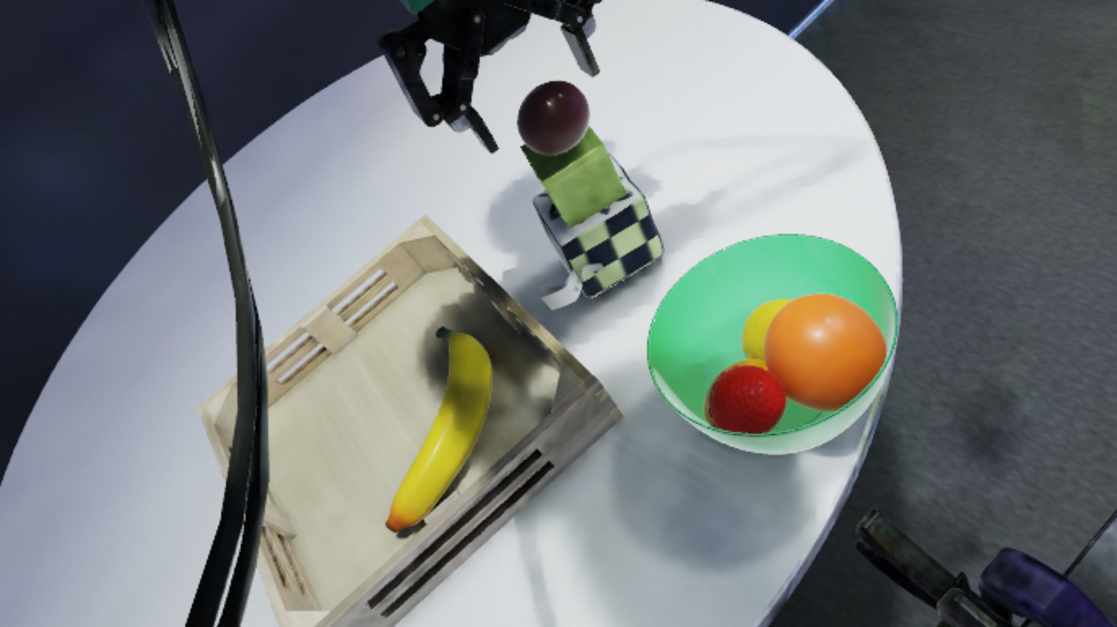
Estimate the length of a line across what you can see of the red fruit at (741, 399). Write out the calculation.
Physical size ≈ 4.4 cm
Opposite edges: (708, 399), (785, 399)
Apparent size = 785 − 708 = 77 px
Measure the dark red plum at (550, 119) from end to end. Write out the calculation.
Physical size ≈ 5.3 cm
Opposite edges: (526, 144), (580, 91)
Apparent size = √((580 − 526)² + (144 − 91)²) = 76 px
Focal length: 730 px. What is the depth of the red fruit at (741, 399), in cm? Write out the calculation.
Depth = focal length × physical size ÷ apparent size = 730 × 4.4 ÷ 77 = 41.7 cm
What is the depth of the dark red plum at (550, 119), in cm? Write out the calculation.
Depth = focal length × physical size ÷ apparent size = 730 × 5.3 ÷ 76 = 50.9 cm
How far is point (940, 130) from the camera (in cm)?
154.7
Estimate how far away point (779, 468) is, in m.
0.49
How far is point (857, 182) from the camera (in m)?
0.59
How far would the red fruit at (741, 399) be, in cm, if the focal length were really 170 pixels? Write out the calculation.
Depth = focal length × physical size ÷ apparent size = 170 × 4.4 ÷ 77 = 9.7 cm
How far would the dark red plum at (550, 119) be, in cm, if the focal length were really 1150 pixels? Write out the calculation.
Depth = focal length × physical size ÷ apparent size = 1150 × 5.3 ÷ 76 = 80.2 cm
